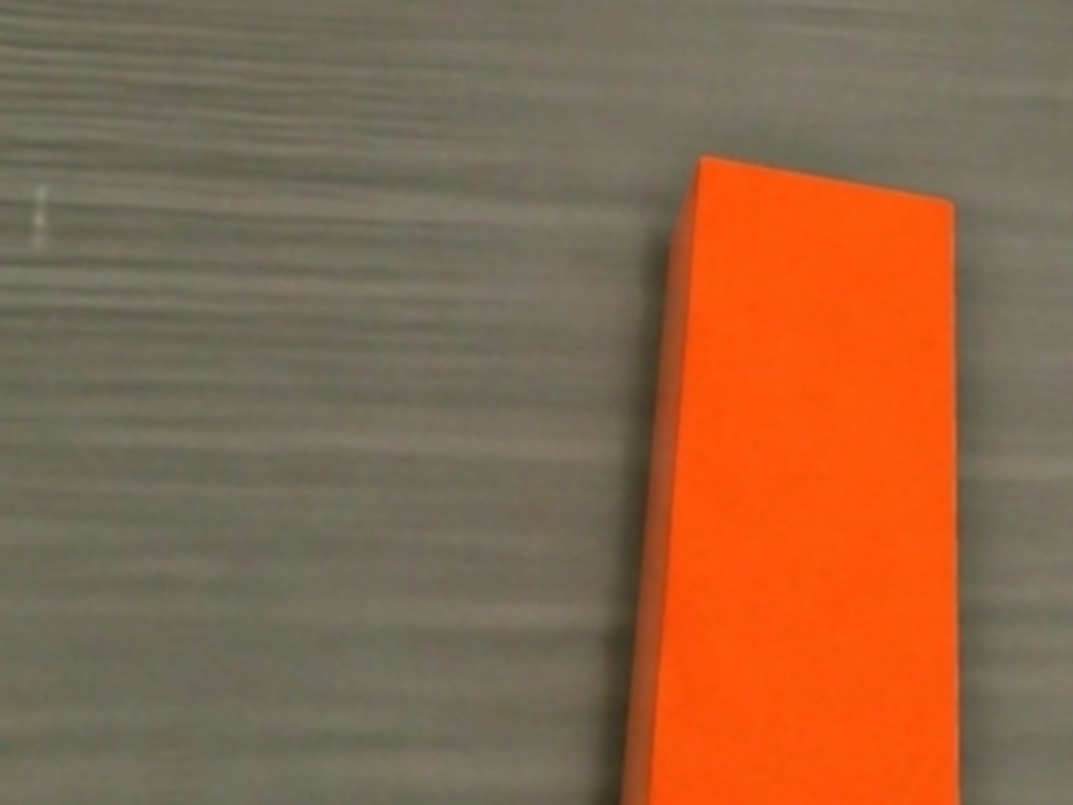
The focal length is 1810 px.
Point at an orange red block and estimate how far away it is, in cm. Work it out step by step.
Position in the image: (754, 571)
Opposite edges: (643, 561), (955, 589)
Size in the image = √((955 − 643)² + (589 − 561)²) = 313 px
Physical size ≈ 2.8 cm
Depth = focal length × physical size ÷ size in the image = 1810 × 2.8 ÷ 313 = 16.2 cm
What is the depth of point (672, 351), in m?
0.174
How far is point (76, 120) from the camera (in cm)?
18.8
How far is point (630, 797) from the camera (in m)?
0.154
